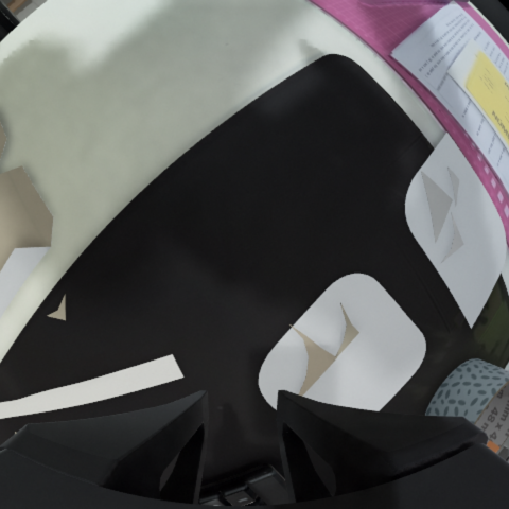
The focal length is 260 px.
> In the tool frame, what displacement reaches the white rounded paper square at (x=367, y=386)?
right by 0.073m, then down by 0.017m, then forward by 0.034m
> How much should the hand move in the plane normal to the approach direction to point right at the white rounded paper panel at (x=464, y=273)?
right by 0.148m, then up by 0.047m
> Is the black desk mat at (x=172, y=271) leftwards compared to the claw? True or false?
true
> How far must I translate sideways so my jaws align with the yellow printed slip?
right by 0.219m
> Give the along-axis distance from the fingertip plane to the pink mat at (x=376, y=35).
0.039m
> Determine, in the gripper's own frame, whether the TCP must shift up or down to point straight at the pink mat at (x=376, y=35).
up
